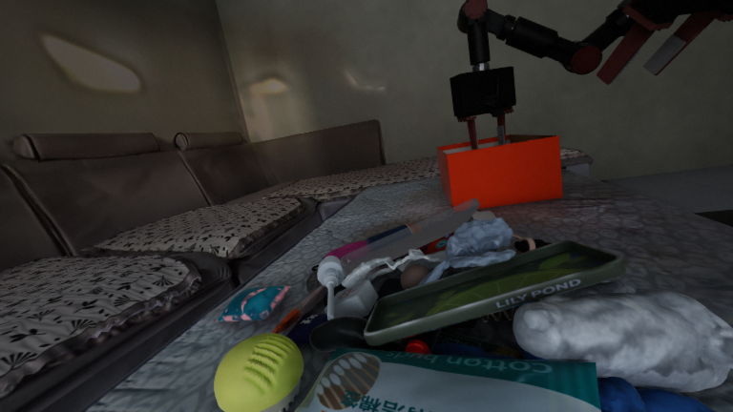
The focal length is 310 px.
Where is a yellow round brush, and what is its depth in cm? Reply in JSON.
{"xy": [261, 368], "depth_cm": 18.1}
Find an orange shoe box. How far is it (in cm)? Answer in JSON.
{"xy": [497, 163], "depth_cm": 54.8}
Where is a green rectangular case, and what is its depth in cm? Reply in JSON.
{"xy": [433, 310], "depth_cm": 20.8}
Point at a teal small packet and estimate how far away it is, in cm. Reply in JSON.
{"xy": [259, 297], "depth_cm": 31.4}
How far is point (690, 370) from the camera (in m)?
0.14
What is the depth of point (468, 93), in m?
0.70
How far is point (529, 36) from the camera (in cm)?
70.1
